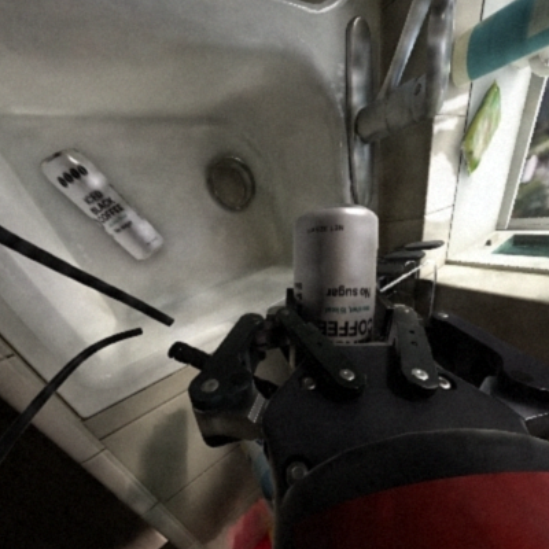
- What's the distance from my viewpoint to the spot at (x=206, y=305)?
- 38.7 cm
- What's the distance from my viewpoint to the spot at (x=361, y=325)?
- 11.8 cm
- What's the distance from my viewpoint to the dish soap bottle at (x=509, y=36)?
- 27.7 cm
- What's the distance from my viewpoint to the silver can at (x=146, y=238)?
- 36.0 cm
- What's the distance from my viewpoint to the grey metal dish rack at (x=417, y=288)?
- 39.9 cm
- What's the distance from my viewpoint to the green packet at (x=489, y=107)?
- 37.3 cm
